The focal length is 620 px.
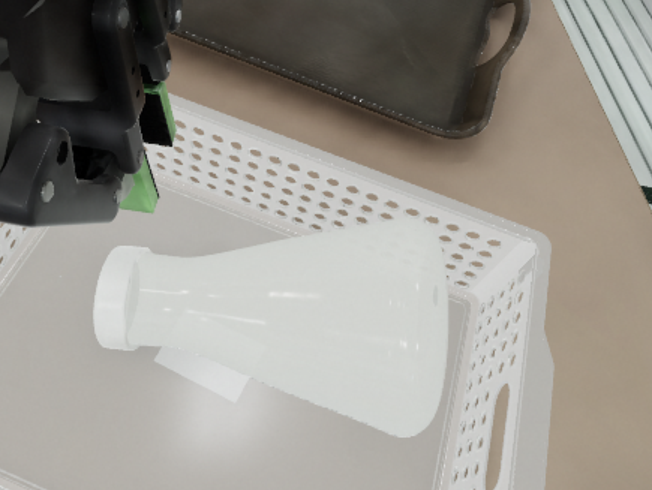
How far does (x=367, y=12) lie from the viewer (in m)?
0.51

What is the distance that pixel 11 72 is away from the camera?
0.13 m

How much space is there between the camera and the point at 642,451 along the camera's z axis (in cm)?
38.4

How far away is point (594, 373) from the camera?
401mm

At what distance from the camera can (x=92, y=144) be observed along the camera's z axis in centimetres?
18.0

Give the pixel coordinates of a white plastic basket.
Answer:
(198,469)

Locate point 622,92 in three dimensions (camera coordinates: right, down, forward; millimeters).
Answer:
(354, -194, 756)

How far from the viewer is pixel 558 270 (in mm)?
431

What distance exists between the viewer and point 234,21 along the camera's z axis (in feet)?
1.55

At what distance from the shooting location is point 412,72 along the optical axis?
48.5 centimetres

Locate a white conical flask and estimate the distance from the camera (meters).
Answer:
(311, 319), 0.285 meters

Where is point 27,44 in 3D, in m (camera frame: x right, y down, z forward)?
(-0.063, -0.043, 0.120)
